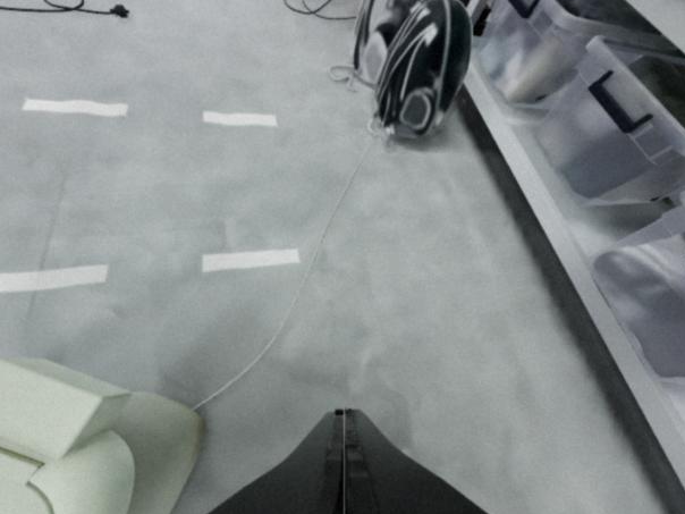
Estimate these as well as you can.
Operator: What's the depth to the black rucksack @ <413, 69>?
(a) 440 millimetres (b) 3005 millimetres (c) 1584 millimetres (d) 835 millimetres
Robot: d
Operator: So which is further, point <41, 464> or point <675, 2>?
(a) point <41, 464> (b) point <675, 2>
Robot: b
Operator: Straight-line distance, point <269, 174> to the black rucksack @ <413, 69>?
(a) 2420 millimetres (b) 1200 millimetres (c) 595 millimetres
Robot: c
Operator: Does point <216, 32> lie farther from the camera than point <250, 222>?
(a) No (b) Yes
Robot: b
